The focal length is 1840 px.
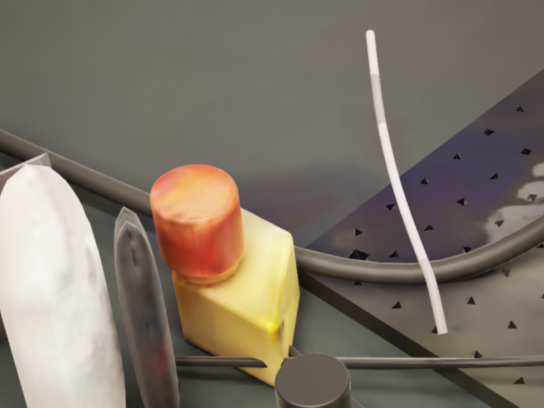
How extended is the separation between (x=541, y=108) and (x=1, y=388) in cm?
32.4

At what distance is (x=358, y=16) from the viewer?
109.1 centimetres

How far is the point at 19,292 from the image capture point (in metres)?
0.739

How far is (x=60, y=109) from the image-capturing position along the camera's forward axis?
1.052 metres

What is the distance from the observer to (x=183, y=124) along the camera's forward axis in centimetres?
103.0

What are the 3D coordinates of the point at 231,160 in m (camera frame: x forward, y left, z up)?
(1.002, 0.022, 0.023)

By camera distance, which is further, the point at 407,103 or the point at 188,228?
the point at 407,103

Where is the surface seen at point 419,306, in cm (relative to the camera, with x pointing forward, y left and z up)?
(88.6, -7.1, -4.9)

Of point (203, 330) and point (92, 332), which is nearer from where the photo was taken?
point (92, 332)

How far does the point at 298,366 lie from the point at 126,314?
0.166 metres

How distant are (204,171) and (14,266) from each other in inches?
5.30

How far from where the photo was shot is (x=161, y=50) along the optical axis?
108.5 cm

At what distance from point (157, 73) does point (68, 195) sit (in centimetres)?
30.4

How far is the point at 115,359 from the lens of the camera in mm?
804

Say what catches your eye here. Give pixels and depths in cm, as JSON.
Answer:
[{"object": "yellow block", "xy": [252, 313], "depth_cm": 84.8}]

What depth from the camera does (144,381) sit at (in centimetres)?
80.4

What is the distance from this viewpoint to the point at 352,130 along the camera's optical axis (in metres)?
1.011

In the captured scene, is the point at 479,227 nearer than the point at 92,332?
No
